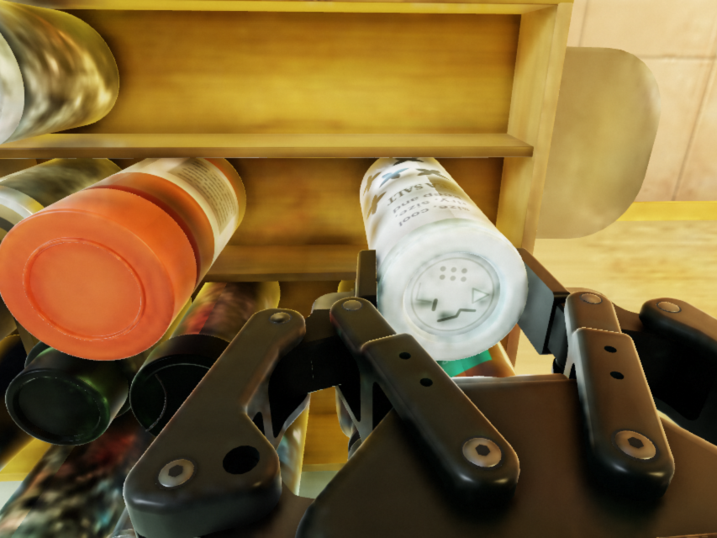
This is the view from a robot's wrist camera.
[request] Of the two, pixel (97, 160) and pixel (610, 469), which one is farther back?
[reply] Pixel (97, 160).
[request] How far does pixel (272, 108) lie from the point of view of this shot?
[reply] About 241 millimetres.
[request] Using depth, how far is pixel (691, 239) from pixel (272, 108)?
[reply] About 1407 millimetres.
[request] Given 600 millimetres, is pixel (258, 282) nearer the camera than that? (yes/no)
[reply] Yes.
[request] Can you tell how far pixel (403, 323) is from the camera?
[reply] About 149 millimetres.
[request] Find the distance between pixel (97, 160) and pixel (610, 469).
[reply] About 258 millimetres.
